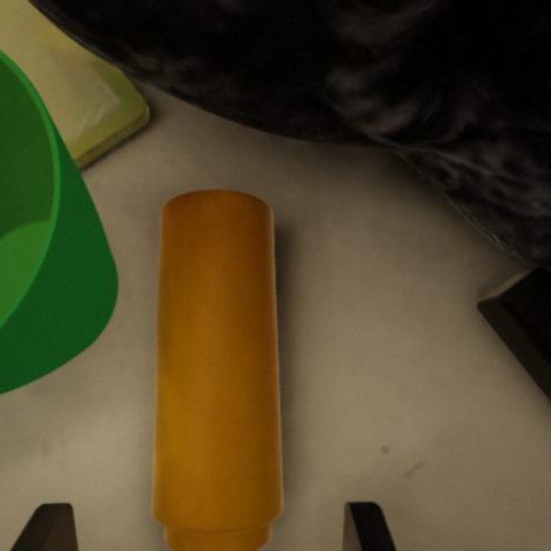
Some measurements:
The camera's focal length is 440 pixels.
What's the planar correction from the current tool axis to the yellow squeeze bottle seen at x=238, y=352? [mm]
Right by 5 mm, then up by 29 mm

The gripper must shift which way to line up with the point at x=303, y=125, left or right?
Right

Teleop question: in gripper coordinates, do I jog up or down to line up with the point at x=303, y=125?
Up

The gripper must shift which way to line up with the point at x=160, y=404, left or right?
Left

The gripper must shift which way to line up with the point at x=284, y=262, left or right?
Right

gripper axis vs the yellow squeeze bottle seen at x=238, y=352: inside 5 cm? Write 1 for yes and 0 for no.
1

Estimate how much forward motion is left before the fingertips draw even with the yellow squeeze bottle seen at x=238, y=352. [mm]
25 mm

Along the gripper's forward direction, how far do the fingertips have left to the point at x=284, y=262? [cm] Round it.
7 cm

